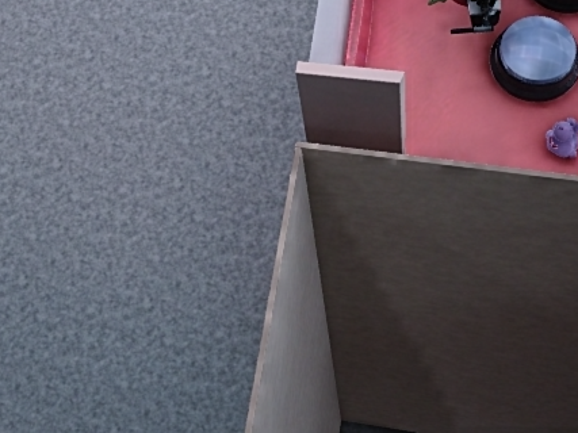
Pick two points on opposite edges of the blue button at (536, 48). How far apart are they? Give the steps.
True span ≈ 8.5 cm
Edge pixels: (536, 16), (536, 101)
Apparent span = 101 - 16 = 85 px
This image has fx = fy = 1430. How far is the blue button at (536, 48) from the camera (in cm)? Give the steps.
Depth = focal length × true span / apparent span = 1430 × 8.5 / 85 = 143.0 cm
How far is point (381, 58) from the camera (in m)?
1.460
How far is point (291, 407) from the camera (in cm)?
137.5
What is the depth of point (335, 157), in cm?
122.0
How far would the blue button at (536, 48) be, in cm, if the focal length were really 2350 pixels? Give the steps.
Depth = focal length × true span / apparent span = 2350 × 8.5 / 85 = 235.0 cm
